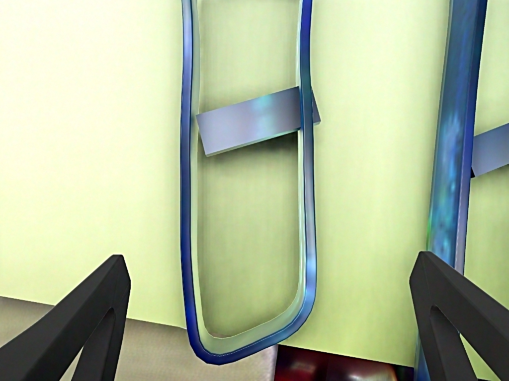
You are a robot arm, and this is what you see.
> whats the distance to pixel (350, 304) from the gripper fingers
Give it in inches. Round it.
3 in
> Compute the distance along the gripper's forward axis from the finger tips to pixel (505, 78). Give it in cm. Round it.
11 cm
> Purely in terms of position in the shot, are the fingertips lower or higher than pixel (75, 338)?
higher
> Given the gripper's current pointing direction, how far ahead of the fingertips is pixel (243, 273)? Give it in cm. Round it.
4 cm
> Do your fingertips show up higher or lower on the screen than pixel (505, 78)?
lower
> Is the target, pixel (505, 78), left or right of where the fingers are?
right
